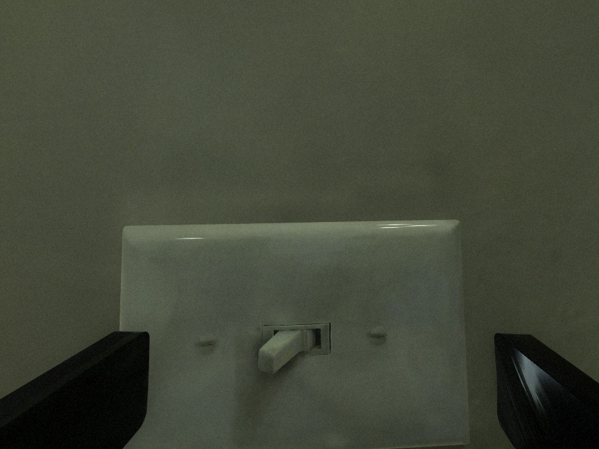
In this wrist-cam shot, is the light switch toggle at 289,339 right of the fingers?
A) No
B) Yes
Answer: A)
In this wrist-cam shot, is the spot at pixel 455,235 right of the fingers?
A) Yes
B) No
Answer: A)
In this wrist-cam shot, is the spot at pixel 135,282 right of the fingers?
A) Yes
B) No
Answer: B)
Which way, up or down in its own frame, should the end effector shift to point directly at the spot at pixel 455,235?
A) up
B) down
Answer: A)
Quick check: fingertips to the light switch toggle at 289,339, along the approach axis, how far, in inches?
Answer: 0.5 inches
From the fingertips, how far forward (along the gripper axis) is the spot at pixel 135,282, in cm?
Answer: 1.5 centimeters
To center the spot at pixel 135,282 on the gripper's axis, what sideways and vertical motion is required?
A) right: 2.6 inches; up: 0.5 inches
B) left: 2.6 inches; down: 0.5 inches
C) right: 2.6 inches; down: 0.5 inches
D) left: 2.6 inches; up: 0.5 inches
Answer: D)
